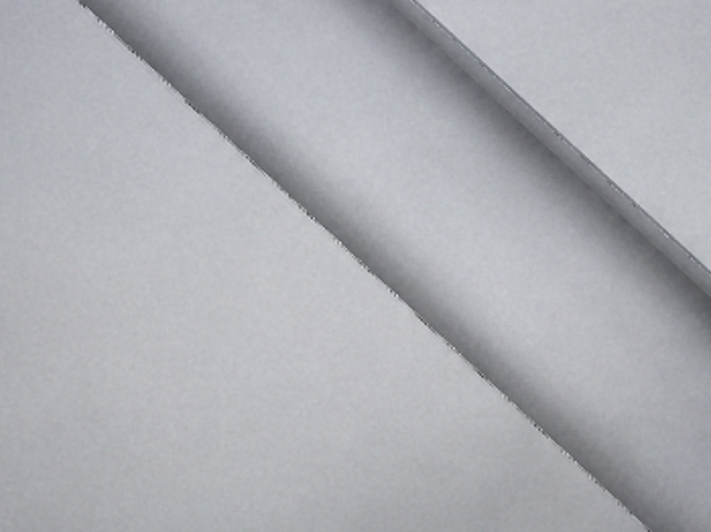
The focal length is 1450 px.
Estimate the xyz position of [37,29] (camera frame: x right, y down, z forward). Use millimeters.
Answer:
(-24, -18, 113)

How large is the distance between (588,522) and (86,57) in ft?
0.171

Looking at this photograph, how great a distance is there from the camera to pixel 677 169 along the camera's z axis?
11.0 cm

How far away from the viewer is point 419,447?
10.9 cm

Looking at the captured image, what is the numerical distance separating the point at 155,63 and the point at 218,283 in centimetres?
2.1

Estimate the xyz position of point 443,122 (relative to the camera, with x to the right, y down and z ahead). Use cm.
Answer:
(0.7, -1.2, 11.9)

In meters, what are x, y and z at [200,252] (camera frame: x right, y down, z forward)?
(-0.012, -0.001, 0.111)

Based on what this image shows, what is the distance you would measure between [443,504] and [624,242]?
0.027 m

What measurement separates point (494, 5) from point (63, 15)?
33mm

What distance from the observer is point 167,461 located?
0.110 metres

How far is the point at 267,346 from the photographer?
0.110 metres

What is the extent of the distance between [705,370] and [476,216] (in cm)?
2.3

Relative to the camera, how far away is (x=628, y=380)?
4.62 inches

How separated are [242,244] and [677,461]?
1.55 inches

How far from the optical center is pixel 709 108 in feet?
0.360

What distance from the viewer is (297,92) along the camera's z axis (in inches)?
4.73

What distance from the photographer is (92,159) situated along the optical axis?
4.41 inches

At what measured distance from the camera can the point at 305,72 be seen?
12.0 cm
